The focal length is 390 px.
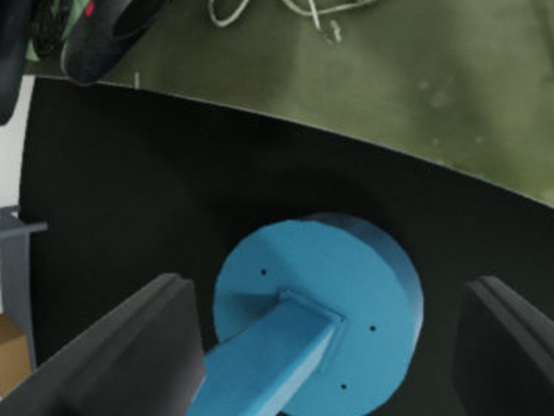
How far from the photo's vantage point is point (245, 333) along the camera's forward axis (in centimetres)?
71.9

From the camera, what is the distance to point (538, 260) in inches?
35.95

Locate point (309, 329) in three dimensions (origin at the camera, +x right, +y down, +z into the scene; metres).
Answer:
(0.069, 0.263, 0.810)

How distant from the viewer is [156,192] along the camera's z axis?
1.505m

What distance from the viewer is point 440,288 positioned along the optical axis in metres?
1.050

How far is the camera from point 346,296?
2.883ft

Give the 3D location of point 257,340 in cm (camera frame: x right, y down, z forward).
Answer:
(-4.0, 25.1, 70.7)

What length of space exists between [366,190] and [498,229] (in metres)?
0.407

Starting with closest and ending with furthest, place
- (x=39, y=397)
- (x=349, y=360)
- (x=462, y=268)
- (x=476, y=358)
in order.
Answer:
1. (x=39, y=397)
2. (x=476, y=358)
3. (x=349, y=360)
4. (x=462, y=268)

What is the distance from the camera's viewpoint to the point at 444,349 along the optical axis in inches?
41.33

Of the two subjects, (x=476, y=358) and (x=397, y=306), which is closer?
(x=476, y=358)

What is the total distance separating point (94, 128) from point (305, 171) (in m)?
1.081

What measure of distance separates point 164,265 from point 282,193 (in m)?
0.608

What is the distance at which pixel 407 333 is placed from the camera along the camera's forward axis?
81.7 cm

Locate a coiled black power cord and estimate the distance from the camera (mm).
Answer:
[42, 17], 497 mm

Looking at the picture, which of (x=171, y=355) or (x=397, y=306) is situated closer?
(x=171, y=355)

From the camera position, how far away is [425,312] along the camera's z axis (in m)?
1.073

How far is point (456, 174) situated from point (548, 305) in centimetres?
47.8
